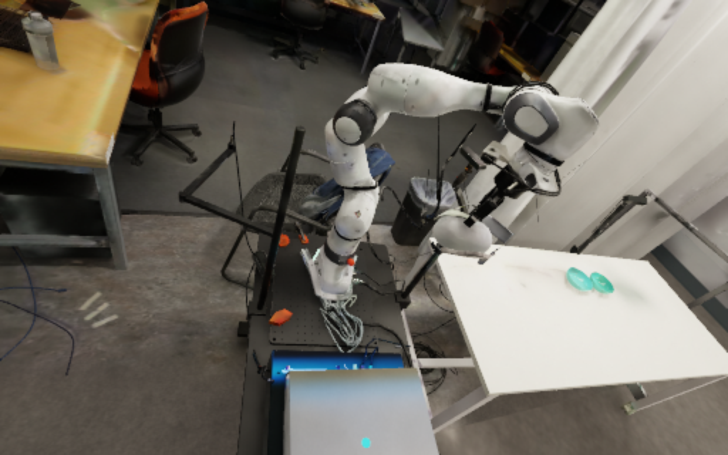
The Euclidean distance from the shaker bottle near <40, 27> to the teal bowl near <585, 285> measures two hundred ninety centimetres.
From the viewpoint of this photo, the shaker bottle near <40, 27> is one hundred fifty-one centimetres away.
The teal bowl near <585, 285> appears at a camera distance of one hundred ninety-six centimetres.
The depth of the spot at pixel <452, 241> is ninety centimetres.
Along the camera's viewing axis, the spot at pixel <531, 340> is one hundred fifty-five centimetres out.
